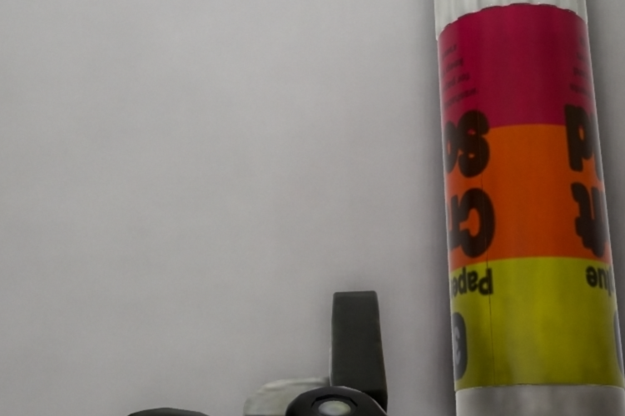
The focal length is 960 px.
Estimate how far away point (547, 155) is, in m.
0.169
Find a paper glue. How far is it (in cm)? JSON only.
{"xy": [513, 139], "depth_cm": 17.0}
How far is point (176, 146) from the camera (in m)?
0.204
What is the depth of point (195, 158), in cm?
20.3
